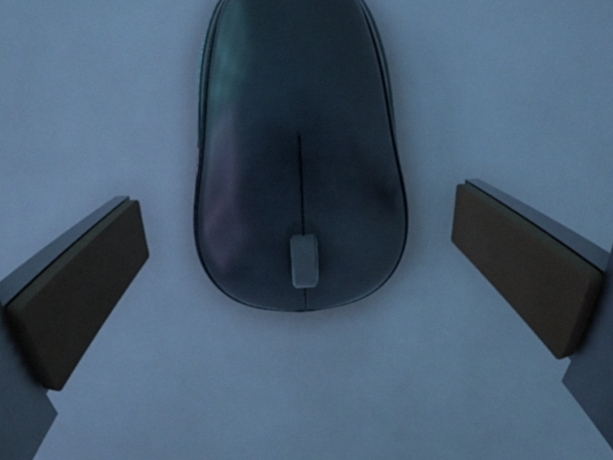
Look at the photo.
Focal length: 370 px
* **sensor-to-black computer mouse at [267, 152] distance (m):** 0.08
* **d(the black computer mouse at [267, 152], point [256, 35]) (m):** 0.03
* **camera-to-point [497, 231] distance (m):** 0.06
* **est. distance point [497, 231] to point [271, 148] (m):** 0.05
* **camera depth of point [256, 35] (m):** 0.07
